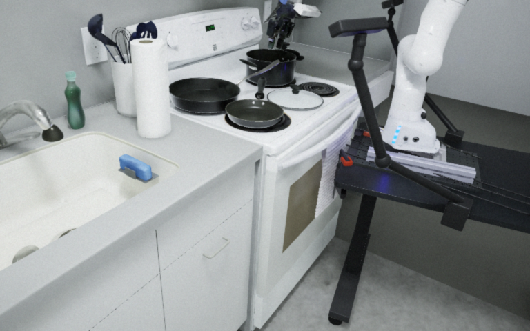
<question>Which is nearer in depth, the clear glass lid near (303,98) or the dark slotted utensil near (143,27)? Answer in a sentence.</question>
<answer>It looks like the dark slotted utensil is nearer.</answer>
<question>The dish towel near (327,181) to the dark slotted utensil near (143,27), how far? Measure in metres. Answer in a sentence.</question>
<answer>It comes to 0.86m.</answer>
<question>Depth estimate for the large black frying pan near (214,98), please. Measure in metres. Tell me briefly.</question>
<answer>Roughly 1.55m.</answer>
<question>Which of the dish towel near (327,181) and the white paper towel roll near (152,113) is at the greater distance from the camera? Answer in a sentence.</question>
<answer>I think the dish towel.</answer>
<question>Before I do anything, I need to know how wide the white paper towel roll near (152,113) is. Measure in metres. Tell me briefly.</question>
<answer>About 0.10m across.</answer>
